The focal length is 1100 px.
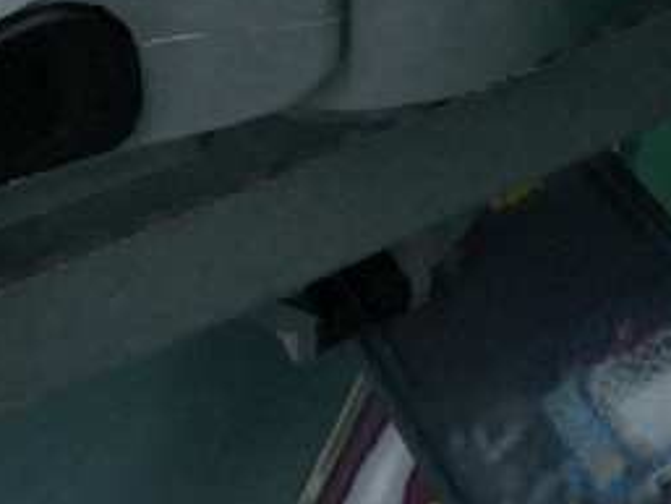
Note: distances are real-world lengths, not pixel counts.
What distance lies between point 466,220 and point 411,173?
43mm

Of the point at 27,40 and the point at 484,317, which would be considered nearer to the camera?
the point at 27,40

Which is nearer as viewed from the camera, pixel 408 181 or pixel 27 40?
pixel 27 40

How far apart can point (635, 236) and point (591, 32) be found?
3.61 inches

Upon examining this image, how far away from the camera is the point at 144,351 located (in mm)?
197

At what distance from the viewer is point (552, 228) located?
0.900 ft

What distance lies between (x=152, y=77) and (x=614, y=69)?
0.358 feet

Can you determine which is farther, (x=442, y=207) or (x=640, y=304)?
(x=640, y=304)

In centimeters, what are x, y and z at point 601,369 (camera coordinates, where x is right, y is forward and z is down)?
(6.0, 25.1, 2.6)

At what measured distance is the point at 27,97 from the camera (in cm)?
11.9

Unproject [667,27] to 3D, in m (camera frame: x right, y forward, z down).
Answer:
(0.062, 0.200, -0.042)

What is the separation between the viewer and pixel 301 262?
200mm

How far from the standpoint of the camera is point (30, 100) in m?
0.120

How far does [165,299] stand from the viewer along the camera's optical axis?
18.8 cm

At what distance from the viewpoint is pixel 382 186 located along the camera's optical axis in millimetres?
194

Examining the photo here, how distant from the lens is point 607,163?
283 mm

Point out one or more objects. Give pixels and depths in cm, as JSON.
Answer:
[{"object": "dark phone", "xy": [557, 346], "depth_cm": 25.4}]
